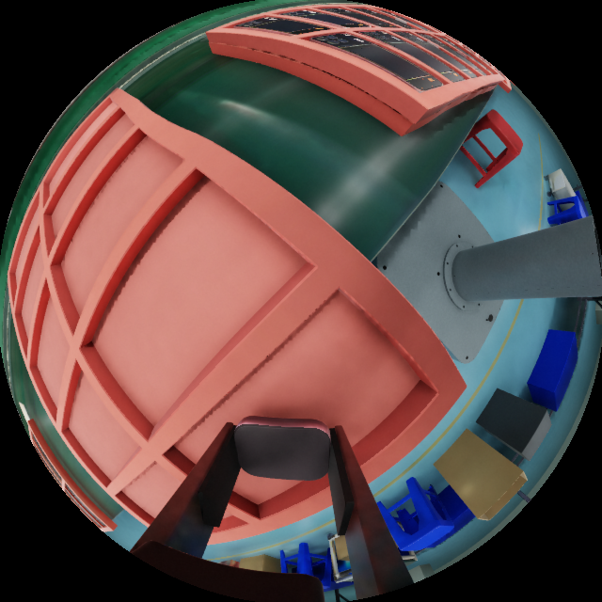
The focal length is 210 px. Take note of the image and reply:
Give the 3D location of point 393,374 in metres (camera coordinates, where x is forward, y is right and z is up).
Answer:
(0.115, 0.057, -0.046)

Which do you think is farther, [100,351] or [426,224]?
[426,224]

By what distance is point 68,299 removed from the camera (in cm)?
10.9

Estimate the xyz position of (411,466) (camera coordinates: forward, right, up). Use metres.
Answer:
(0.918, 0.710, -1.060)

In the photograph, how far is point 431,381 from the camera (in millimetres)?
100

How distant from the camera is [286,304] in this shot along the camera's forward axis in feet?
0.321

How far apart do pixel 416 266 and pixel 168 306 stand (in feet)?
2.113

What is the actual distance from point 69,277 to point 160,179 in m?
0.141

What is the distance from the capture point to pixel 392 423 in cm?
10.9

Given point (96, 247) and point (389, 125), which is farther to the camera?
point (389, 125)

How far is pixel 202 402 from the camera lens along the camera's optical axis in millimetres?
99

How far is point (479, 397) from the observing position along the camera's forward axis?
36.28 inches

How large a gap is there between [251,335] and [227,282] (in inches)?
1.45

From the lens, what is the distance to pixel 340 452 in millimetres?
74

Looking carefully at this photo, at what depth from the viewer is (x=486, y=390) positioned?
92.2cm

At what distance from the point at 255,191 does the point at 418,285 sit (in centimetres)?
61.1

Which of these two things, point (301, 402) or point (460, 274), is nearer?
point (301, 402)

